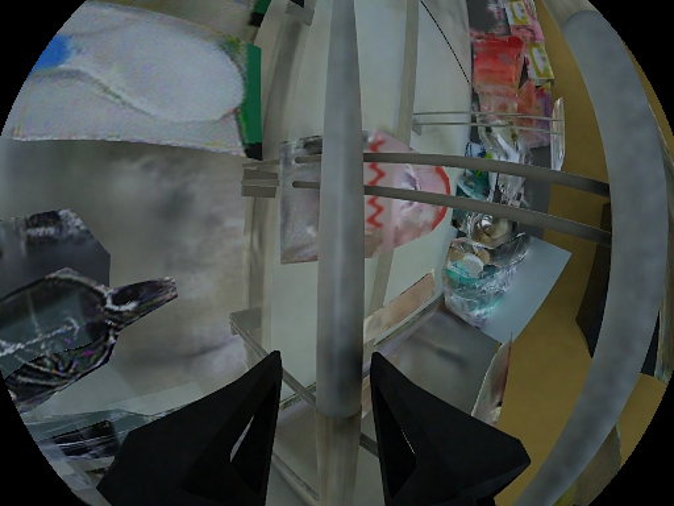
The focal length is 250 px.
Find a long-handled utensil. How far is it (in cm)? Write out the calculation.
Position in the image: (344, 248)
Endpoints: (318, 252), (364, 253)
Apparent span = sqrt((364 - 318)**2 + (253 - 252)**2) = 46 px
Physical span ~ 1.8 cm
Distance from the camera = focal length * physical span / apparent span = 250 * 1.8 / 46 = 9.8 cm
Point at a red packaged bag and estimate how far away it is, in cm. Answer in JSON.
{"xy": [498, 65], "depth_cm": 62.9}
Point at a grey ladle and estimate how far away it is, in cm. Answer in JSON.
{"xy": [608, 307], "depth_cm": 3.5}
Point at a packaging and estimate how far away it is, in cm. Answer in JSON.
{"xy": [478, 295], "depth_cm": 68.6}
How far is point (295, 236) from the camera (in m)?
0.15
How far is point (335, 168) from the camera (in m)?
0.09
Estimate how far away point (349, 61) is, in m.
0.09
